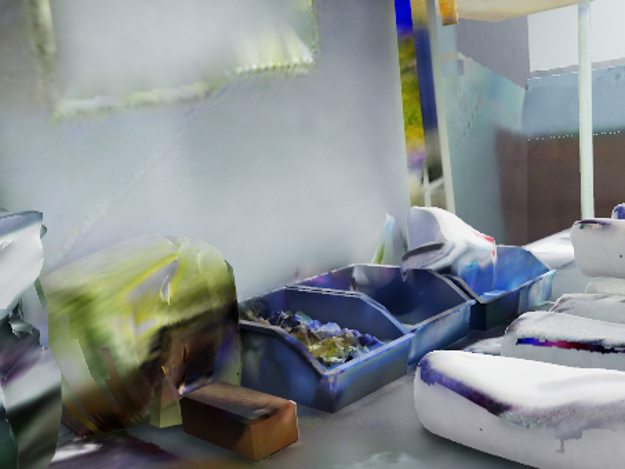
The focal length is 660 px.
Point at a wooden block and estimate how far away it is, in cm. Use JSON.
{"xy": [229, 413], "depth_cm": 52.7}
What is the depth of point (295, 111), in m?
0.794
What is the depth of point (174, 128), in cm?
67.3
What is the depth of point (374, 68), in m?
0.896
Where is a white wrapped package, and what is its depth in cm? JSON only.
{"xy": [570, 432], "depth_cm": 43.3}
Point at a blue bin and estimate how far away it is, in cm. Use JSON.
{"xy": [447, 320], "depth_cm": 72.8}
